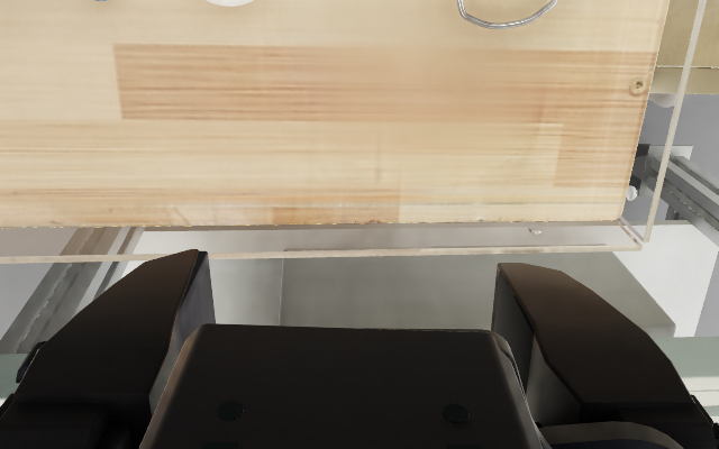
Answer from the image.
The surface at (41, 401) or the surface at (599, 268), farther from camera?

surface at (599, 268)

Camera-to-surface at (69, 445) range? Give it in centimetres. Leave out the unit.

7.9

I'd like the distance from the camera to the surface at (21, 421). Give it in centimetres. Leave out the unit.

8.2

